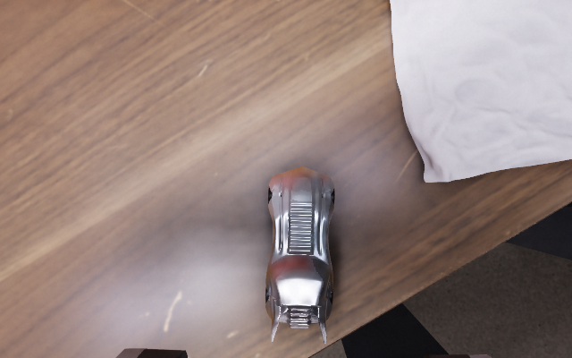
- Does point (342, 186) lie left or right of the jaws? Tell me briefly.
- Right for point (342, 186).
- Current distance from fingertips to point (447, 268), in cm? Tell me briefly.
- 10.4 cm, roughly.
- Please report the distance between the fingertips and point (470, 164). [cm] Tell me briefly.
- My estimate: 11.9 cm.
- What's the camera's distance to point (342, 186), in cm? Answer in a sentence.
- I'd say 16.0 cm.
